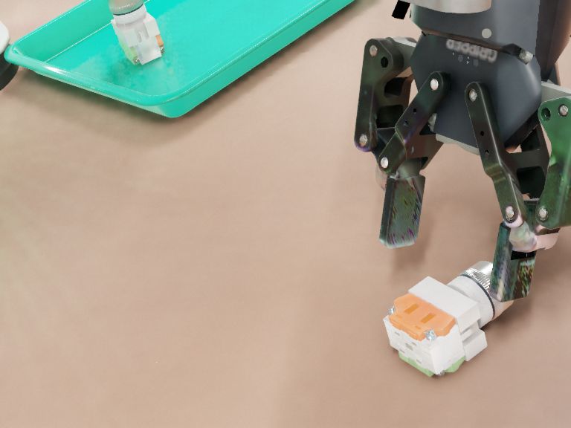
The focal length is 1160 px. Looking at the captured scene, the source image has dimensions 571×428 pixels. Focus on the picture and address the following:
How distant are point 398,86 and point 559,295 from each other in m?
0.136

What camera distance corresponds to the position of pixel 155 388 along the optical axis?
623 mm

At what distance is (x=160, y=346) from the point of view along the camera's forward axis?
0.652 m

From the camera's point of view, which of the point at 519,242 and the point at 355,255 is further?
the point at 355,255

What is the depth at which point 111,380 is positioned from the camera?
2.097 ft

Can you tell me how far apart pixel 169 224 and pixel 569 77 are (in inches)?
11.15

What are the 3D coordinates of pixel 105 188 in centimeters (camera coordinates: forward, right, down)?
(81.9, -12.7, -1.8)

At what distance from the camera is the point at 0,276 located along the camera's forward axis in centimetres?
76.0

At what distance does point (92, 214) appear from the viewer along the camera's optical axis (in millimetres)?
794

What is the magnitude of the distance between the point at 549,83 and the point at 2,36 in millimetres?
622

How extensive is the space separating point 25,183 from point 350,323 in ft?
1.104

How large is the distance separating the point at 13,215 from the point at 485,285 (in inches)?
15.12

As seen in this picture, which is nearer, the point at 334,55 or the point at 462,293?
the point at 462,293

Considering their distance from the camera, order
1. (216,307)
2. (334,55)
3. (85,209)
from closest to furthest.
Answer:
(216,307), (85,209), (334,55)

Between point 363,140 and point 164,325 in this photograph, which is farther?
point 164,325

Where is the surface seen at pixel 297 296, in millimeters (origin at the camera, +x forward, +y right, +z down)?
(656, 7, 47)

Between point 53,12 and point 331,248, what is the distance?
1.851 ft

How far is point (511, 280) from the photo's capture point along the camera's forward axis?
540 millimetres

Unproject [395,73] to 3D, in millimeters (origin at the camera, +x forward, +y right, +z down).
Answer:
(584, 56, -71)

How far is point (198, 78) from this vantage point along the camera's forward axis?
0.857 metres

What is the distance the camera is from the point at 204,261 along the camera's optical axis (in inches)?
27.93

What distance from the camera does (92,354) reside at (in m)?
0.663

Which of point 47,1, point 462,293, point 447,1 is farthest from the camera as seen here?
point 47,1
